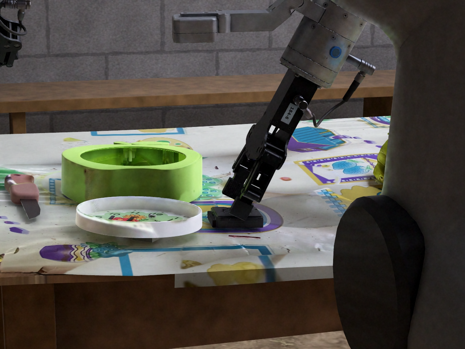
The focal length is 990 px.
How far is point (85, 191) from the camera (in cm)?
105.4
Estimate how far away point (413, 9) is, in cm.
51.9
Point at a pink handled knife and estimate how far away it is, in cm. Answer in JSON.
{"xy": [20, 185], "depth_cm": 107.0}
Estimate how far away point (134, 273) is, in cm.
83.2
